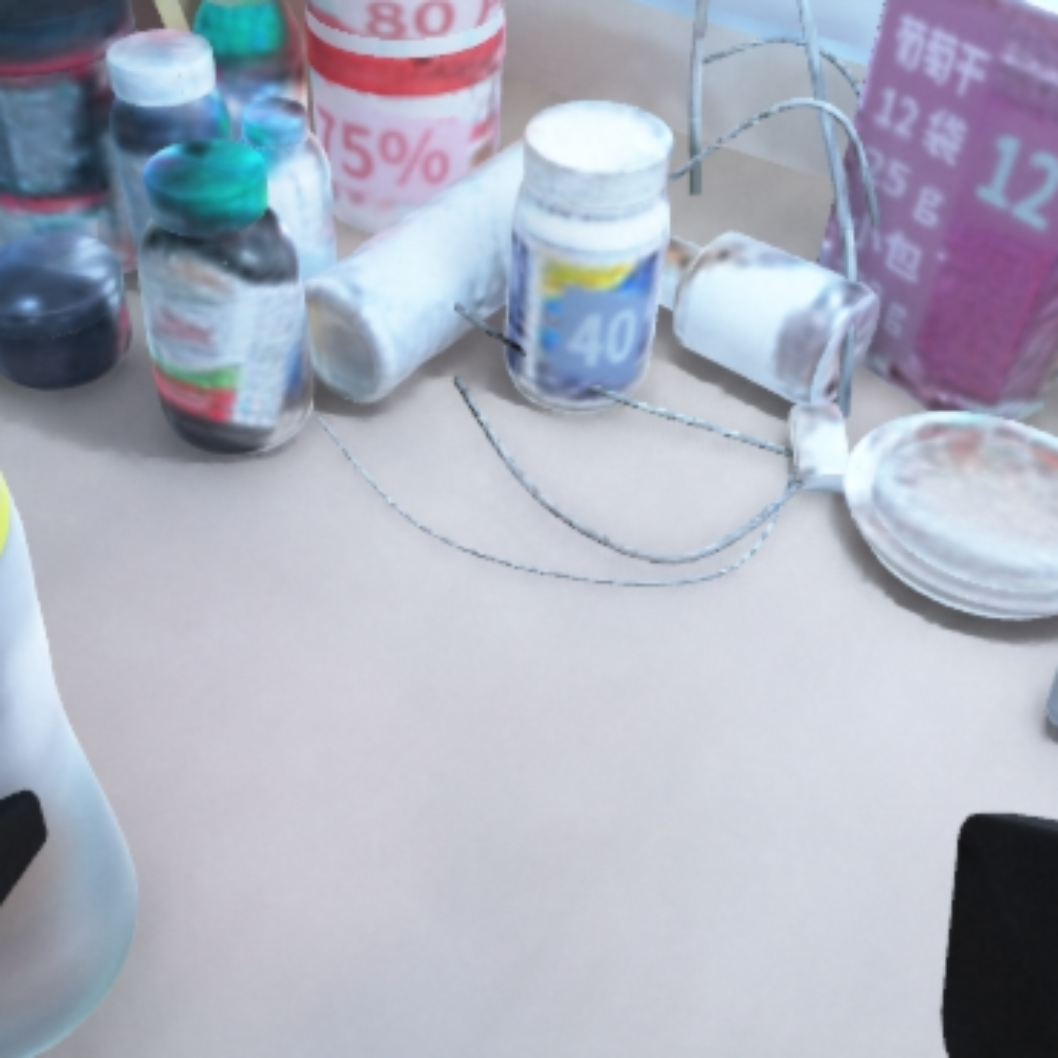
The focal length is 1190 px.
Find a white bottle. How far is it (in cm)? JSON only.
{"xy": [562, 286], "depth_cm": 44.4}
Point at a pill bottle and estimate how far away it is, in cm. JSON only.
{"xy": [205, 343], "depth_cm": 42.5}
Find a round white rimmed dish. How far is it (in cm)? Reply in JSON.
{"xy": [941, 536], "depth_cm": 42.4}
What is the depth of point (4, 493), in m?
0.209
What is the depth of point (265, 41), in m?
0.522
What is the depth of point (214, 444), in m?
0.459
